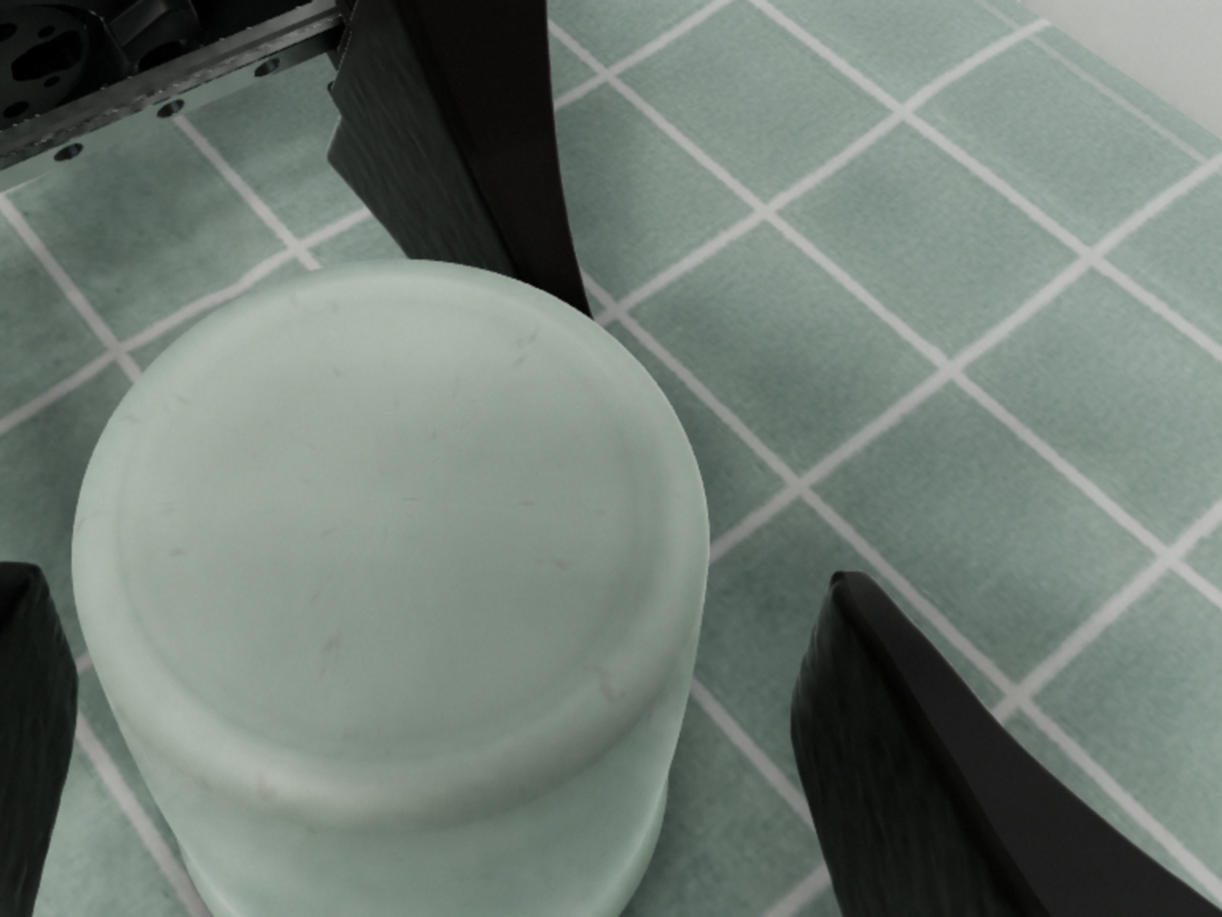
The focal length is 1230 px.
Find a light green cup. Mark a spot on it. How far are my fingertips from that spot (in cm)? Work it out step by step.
Where the fingertips would meet: at (433, 593), depth ≈ 14.5 cm
Light green cup: at (424, 510), depth ≈ 11.4 cm
Ahead = object depth - fingertip depth = 11.4 - 14.5 = -3.1 cm
Right of the fingertips ≈ 0.0 cm
Down from the fingertips ≈ -1.1 cm
Total distance = √(ahead² + right² + down²) = √((-3.1)² + 0.0² + (-1.1)²) = 3.3 cm
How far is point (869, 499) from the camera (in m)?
0.210
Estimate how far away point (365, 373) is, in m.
0.122
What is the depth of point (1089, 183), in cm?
23.9
